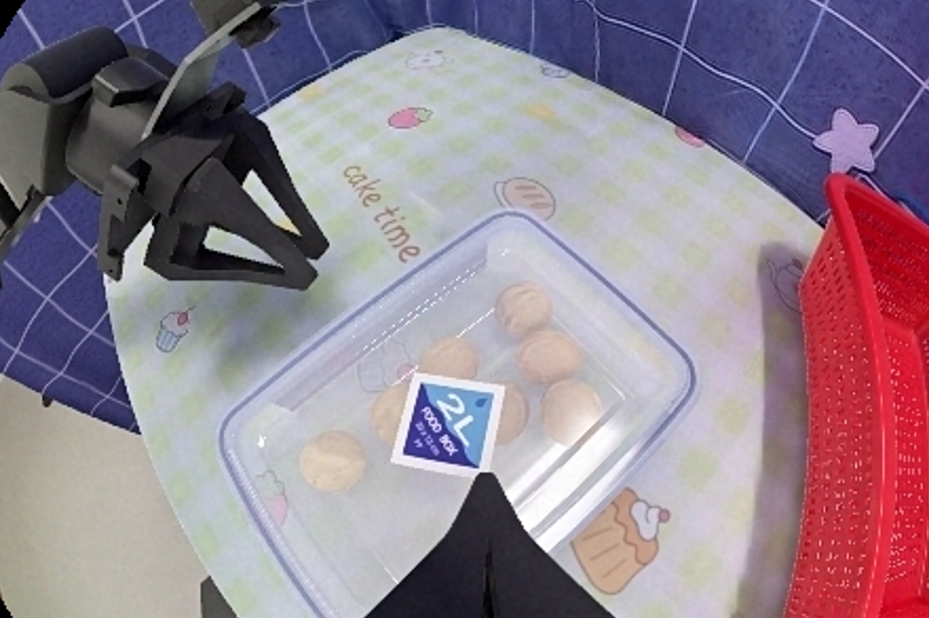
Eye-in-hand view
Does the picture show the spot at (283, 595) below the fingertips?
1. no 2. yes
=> 2
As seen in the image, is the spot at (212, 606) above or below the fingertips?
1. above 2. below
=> 2
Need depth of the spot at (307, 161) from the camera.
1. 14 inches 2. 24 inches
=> 1
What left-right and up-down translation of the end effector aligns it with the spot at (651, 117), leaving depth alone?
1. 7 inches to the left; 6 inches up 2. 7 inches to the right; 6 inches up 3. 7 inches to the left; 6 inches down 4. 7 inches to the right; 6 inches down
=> 2
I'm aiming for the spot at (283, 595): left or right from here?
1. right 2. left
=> 2
